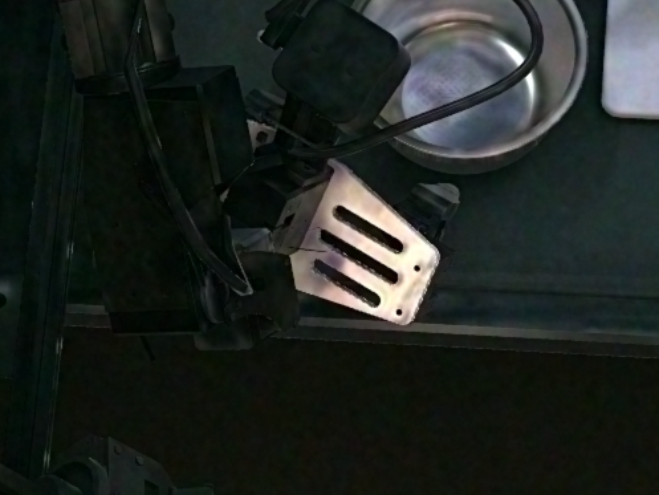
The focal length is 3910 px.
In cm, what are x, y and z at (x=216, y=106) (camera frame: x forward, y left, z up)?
(165.9, 4.8, 6.0)

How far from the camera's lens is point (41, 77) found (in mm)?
1978

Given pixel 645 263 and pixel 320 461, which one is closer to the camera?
pixel 645 263

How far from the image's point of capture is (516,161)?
1948 mm

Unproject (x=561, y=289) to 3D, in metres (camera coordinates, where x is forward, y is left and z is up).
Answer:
(1.913, -0.114, -0.021)

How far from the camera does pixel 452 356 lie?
274.2 cm

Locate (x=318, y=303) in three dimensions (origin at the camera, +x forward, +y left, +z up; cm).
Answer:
(191.6, 0.5, -2.7)

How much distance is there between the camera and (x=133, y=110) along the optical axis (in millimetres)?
1664

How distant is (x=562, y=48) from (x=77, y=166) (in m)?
0.248

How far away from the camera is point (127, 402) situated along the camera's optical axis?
2732 millimetres

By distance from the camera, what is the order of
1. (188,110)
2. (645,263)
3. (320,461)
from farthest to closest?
(320,461)
(645,263)
(188,110)

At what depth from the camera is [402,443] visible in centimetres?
271.2

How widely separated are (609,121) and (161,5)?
36.6 centimetres

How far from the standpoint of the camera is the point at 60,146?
1.944m

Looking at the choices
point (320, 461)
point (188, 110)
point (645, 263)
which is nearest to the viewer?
point (188, 110)

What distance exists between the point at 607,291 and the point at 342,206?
18.3cm

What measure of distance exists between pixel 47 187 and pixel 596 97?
0.279m

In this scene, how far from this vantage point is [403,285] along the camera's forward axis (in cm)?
178.5

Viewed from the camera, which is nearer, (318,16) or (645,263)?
(318,16)

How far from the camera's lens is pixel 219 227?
5.584ft

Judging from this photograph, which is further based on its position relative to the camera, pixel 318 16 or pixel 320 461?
pixel 320 461

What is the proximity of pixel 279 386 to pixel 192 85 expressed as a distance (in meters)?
1.098

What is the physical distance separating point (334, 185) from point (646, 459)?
956 mm
